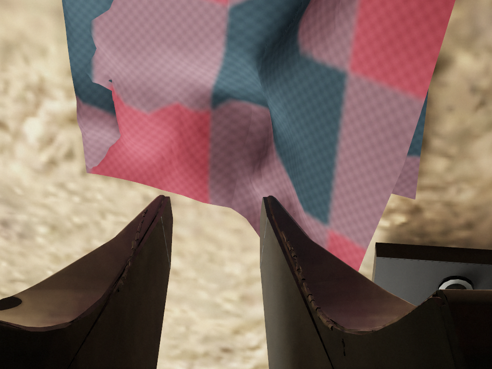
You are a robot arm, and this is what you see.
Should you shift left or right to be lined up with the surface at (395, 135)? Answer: right
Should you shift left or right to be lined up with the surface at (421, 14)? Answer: right
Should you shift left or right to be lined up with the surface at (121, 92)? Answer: left
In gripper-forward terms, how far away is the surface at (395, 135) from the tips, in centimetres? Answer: 2.0 centimetres
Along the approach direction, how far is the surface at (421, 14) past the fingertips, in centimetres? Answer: 3.1 centimetres
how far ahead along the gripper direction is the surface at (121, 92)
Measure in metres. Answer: 0.088 metres
